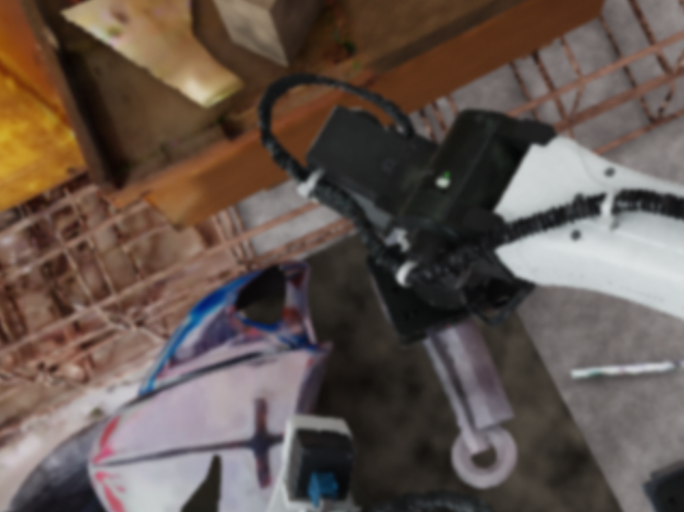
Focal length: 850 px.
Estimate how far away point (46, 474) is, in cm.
83.0
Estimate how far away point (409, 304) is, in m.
0.597
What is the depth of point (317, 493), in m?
0.418
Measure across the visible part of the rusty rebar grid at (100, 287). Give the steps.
Physical size ~ 27.1 cm
Endpoints: (55, 191), (139, 371)
Size in the image = sqrt((139 - 55)**2 + (371 - 191)**2) = 199 px
